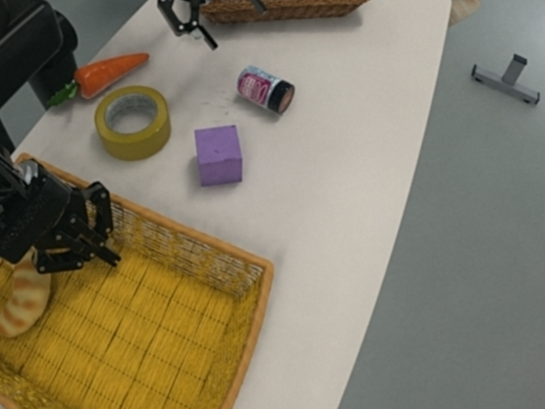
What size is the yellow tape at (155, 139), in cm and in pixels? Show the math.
Actual span ≈ 10.6 cm
Opposite edges: (98, 132), (169, 114)
Apparent span = √((169 − 98)² + (132 − 114)²) = 73 px
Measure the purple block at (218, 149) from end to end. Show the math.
Actual span ≈ 7.9 cm
Opposite edges: (215, 127), (223, 183)
Apparent span = √((223 − 215)² + (183 − 127)²) = 57 px
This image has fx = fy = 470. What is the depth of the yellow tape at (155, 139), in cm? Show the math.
Distance = focal length × actual span ÷ apparent span = 470 × 10.6 ÷ 73 = 68.2 cm
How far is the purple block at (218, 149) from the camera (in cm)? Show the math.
Distance = focal length × actual span ÷ apparent span = 470 × 7.9 ÷ 57 = 65.1 cm
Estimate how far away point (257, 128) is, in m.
0.71
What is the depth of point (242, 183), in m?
0.66
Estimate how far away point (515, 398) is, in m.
1.14
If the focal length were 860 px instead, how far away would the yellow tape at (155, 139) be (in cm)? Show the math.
Distance = focal length × actual span ÷ apparent span = 860 × 10.6 ÷ 73 = 124.9 cm
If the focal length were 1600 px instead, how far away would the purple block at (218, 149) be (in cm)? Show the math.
Distance = focal length × actual span ÷ apparent span = 1600 × 7.9 ÷ 57 = 221.8 cm
